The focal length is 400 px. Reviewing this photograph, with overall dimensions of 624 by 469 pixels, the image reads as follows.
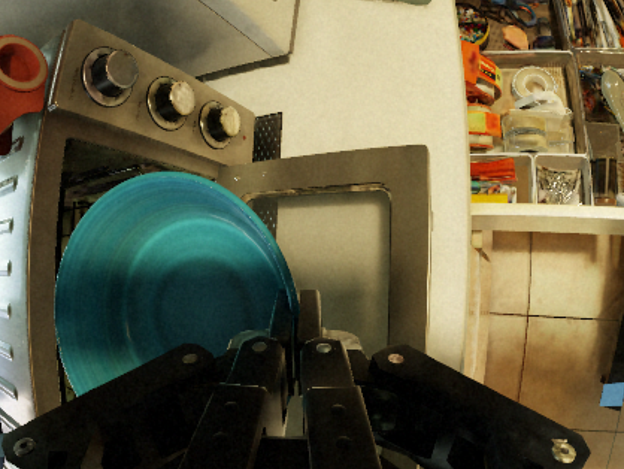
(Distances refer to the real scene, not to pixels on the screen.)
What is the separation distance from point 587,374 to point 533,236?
0.464 m

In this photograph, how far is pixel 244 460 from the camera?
59 mm

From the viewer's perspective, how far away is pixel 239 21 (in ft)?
1.117

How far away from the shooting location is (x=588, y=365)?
97.0cm

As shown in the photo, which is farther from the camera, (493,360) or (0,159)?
(493,360)

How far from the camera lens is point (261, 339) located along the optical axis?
104mm

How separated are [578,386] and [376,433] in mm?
1255

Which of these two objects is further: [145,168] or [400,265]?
[145,168]

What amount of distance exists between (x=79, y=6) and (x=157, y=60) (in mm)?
125

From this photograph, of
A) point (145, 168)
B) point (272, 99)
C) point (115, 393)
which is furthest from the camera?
point (272, 99)

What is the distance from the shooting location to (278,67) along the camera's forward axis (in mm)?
436

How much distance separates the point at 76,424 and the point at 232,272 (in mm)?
108

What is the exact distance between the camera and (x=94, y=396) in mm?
78

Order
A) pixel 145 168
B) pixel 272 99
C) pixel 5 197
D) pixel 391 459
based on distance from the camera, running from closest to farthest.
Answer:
pixel 5 197, pixel 391 459, pixel 145 168, pixel 272 99

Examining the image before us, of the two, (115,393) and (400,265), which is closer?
(115,393)

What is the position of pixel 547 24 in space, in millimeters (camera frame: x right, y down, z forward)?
(334, -312, 455)

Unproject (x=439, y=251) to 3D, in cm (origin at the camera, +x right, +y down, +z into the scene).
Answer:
(11.2, 1.4, 33.8)

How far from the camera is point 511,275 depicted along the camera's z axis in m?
1.119

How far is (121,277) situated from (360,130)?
10.83 inches

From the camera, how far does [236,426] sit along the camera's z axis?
2.63 inches

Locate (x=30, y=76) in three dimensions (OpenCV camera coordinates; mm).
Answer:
(-183, -109, 205)

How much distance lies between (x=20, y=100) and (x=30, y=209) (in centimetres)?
6.8

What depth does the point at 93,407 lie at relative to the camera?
0.075 metres
